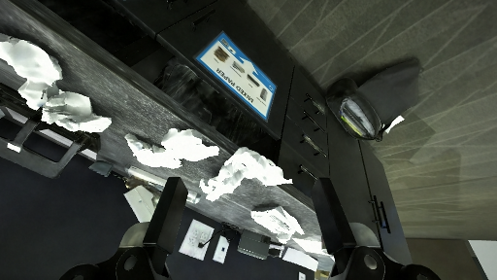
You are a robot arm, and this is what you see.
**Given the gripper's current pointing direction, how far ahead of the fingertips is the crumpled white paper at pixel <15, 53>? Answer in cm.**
21.0 cm.

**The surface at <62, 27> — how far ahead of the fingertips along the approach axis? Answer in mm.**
260 mm.

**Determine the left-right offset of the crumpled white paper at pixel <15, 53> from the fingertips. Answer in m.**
Left by 0.367 m.

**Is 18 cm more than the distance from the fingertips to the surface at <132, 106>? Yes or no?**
No.

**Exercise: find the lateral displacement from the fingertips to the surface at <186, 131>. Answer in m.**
Left by 0.127 m.

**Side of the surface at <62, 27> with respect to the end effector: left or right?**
Left.

